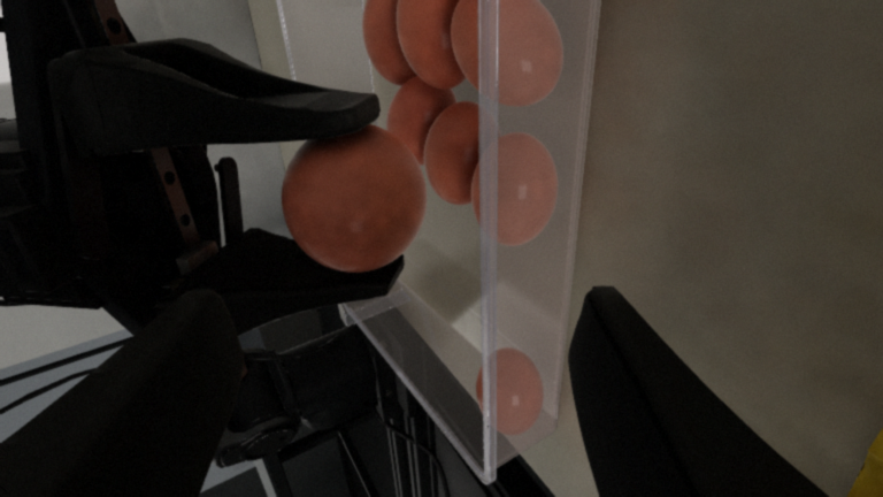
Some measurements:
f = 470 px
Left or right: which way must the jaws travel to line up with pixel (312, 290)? Left.
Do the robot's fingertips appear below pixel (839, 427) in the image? Nope.
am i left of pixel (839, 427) Yep.
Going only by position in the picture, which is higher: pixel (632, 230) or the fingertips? Pixel (632, 230).
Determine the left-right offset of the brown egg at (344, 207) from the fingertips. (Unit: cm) 1.7 cm to the left.
